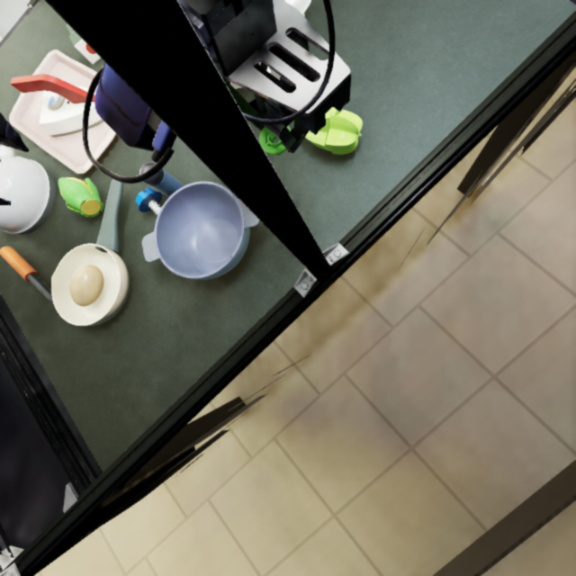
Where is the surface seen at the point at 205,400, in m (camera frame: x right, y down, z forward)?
(-0.107, 0.147, 0.410)

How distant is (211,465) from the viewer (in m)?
1.178

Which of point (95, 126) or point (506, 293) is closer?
point (95, 126)

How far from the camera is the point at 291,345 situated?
1160 mm

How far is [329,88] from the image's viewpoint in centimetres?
19.6

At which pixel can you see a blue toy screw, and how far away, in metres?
(142,199), 0.427 metres

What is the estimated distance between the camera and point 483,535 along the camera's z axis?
94.2cm

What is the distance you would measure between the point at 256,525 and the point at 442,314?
38.41 inches

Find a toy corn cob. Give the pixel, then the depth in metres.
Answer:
(89, 199), 0.454 metres

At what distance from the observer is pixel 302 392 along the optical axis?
1.129 m

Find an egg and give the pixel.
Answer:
(83, 296)

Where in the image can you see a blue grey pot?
[215,236]

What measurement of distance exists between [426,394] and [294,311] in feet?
2.752

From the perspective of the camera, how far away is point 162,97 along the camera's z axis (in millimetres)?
78

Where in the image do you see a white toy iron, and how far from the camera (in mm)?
(63, 103), 492 mm

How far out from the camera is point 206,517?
115.9cm

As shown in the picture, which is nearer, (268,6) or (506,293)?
(268,6)

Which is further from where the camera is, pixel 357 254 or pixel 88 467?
pixel 88 467

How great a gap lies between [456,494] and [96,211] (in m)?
1.217

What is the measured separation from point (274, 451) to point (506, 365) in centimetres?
81.7

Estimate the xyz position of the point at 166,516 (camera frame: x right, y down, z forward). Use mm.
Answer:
(-463, 867, 1198)

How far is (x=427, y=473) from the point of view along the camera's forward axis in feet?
3.292
